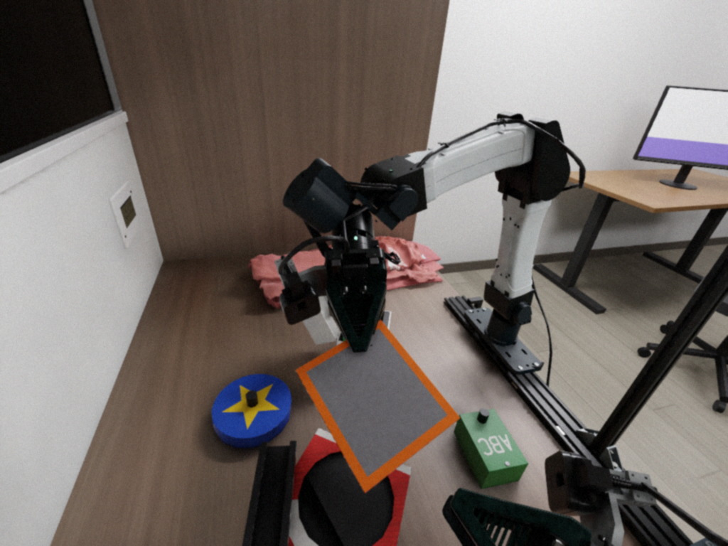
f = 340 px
Distance from the point at (x=89, y=479) to the plate located at (x=404, y=416)? (in cm) Use a full sentence. The Euclidean distance from the plate located at (x=404, y=416) to the point at (x=89, y=479) measures 50.1 cm.
Distance from the round lid located at (x=255, y=410) to the letter box located at (x=483, y=442)? (in cm) Use a full sentence. The Euclidean distance from the letter box located at (x=483, y=442) to the round lid located at (x=255, y=410) measures 37.3 cm.
Distance from the round tin located at (x=266, y=437) to the point at (x=365, y=479)? (in cm) Use a full sentence. The Euclidean distance from the point at (x=365, y=479) to the round tin located at (x=266, y=437) measures 32.9 cm.
Distance from the point at (x=217, y=217) to the point at (x=431, y=254)? (in cm) Use a full sentence. The Euclidean distance from the point at (x=431, y=254) to the point at (x=217, y=217) measures 67.3 cm.
Distance from the point at (x=181, y=307) to the point at (x=325, y=34)? (in cm) Use a full sentence. The Euclidean distance from the point at (x=325, y=34) to the point at (x=181, y=307) measures 76.1 cm.
Depth of the plate located at (x=404, y=416) from the viewer? (in cm) Use a full sentence. Looking through the camera, the plate located at (x=404, y=416) is about 31.0 cm away.
